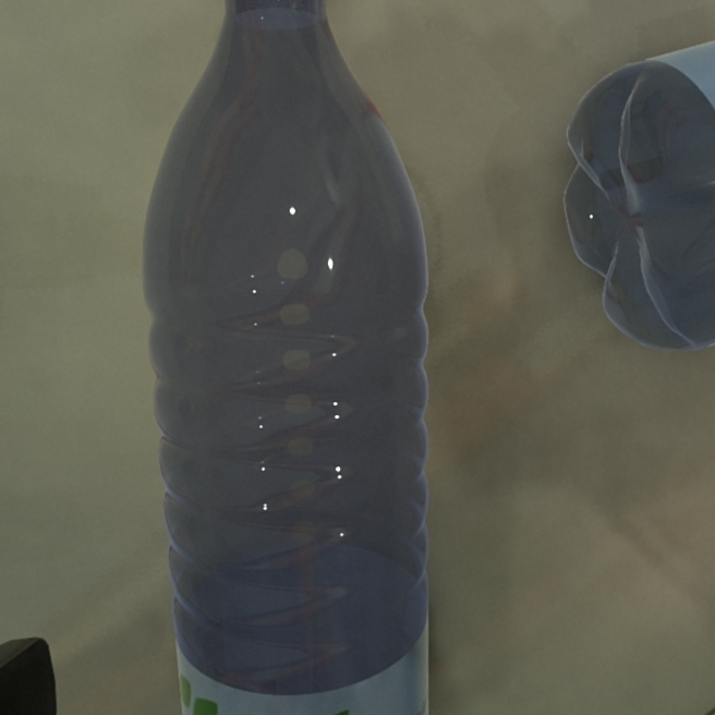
Query: Which object lies further away from the lens, the spot at pixel [397, 685] or the spot at pixel [25, 507]?
Result: The spot at pixel [25, 507], it's more distant.
Query: Estimate depth: the spot at pixel [47, 501]. No need to be exact.
Result: It's about 24 centimeters away.
Query: How far back from the lens is the spot at pixel [594, 297]? No need to be exact.
Result: Its depth is about 24 centimeters.
Query: Give the 3D distance separating the spot at pixel [25, 507] and the spot at pixel [594, 297]. No need to be exact.
Result: Estimated: 21 centimeters.
Query: Say which is more distant from the camera: the spot at pixel [509, 679] or the spot at pixel [318, 698].
Result: My answer is the spot at pixel [509, 679].
Query: For this image, determine the depth of the spot at pixel [596, 47]. No need to be exact.
Result: 22 centimeters from the camera.
Query: What is the direct line distance between the spot at pixel [47, 501] and the spot at pixel [509, 679]? No need to be exact.
Result: 19 centimeters or so.
